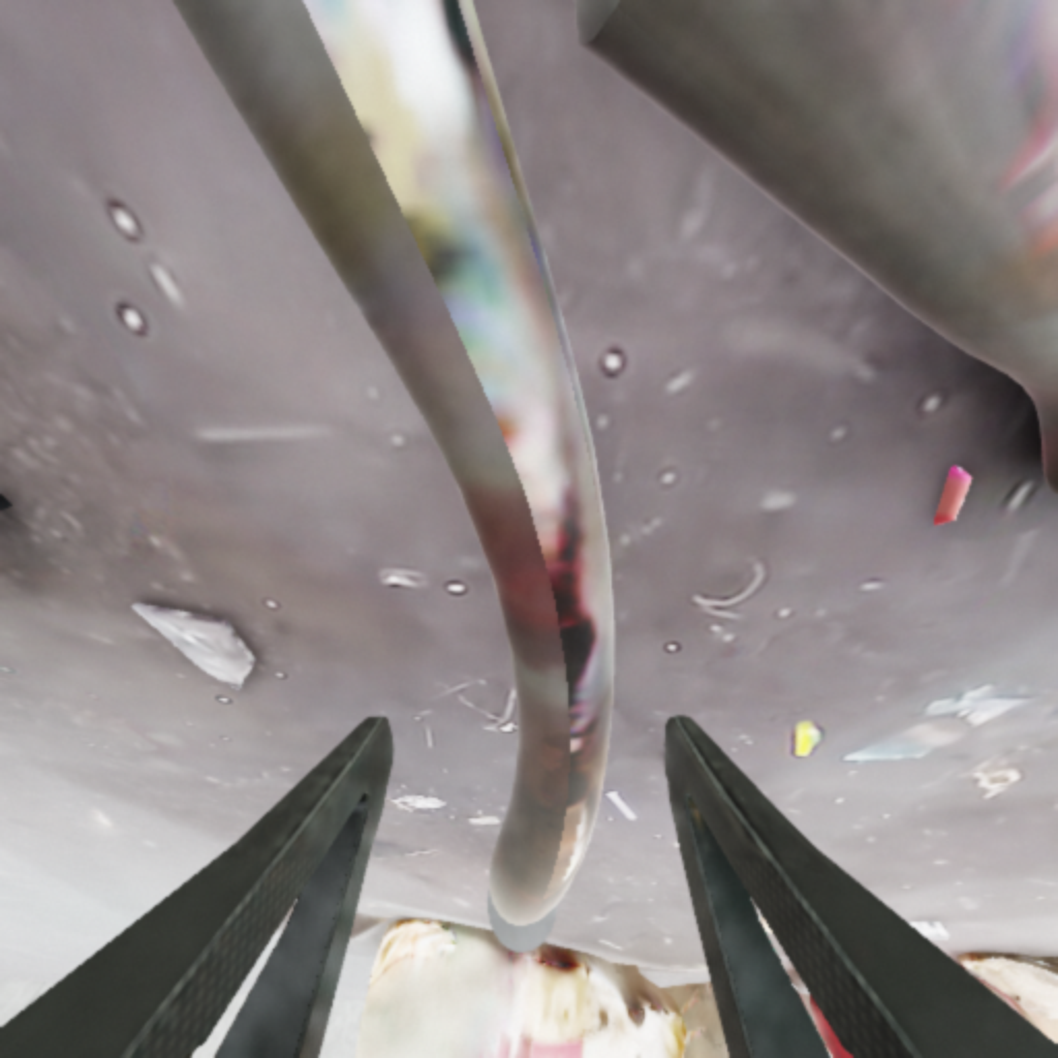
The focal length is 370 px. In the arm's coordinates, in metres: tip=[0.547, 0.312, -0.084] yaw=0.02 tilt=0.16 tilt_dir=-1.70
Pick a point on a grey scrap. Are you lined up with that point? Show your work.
Grey scrap: at (234, 660)
Where the gripper would land: (528, 705)
Error right in the picture: about -0.139 m
Error up in the picture: about -0.055 m, ignoring height (the point only appears above the landing spot because of the viewpoint)
Picture right, in the arm's axes = (cos(yaw), sin(yaw)) = (cos(0.02), sin(0.02)) = (1.000, 0.020)
Picture up, in the arm's axes = (-sin(yaw), cos(yaw)) = (-0.020, 1.000)
Move = error right * picture right + error up * picture up = -0.139 * (1.000, 0.020) + (-0.055) * (-0.020, 1.000) = (-0.138, -0.058) m
Target = tip + move = (0.547, 0.312) + (-0.138, -0.058) = (0.409, 0.254) m
Length of the move = sqrt((-0.138)^2 + (-0.058)^2) = 0.150 m
Lined up (within 0.02 m)? 0.150 >= 0.02, so no
